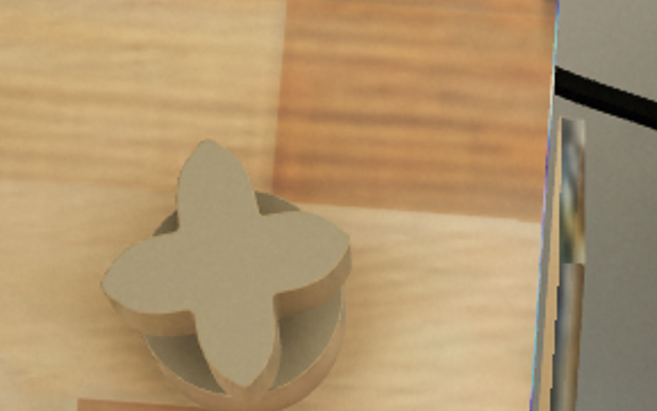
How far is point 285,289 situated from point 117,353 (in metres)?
0.061

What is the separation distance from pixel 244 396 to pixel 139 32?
7.4cm

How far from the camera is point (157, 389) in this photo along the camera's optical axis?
49.7 cm

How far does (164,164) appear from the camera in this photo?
1.646 ft

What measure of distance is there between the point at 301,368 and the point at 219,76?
0.185ft

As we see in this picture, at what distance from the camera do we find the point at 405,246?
0.499m

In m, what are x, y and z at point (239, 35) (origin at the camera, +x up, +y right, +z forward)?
(0.025, -0.013, 0.505)

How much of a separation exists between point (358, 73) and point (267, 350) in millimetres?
74

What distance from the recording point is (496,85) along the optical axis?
1.650ft

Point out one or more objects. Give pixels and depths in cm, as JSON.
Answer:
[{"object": "wooden plus", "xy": [239, 264], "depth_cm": 44.3}]

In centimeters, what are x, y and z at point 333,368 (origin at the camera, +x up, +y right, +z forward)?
(-2.4, 0.1, 49.7)

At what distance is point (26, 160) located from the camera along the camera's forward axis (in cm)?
50.2

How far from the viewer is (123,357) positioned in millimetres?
498

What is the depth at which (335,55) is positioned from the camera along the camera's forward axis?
1.653ft

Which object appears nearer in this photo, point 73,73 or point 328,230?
point 328,230

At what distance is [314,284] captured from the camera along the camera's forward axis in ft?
1.459
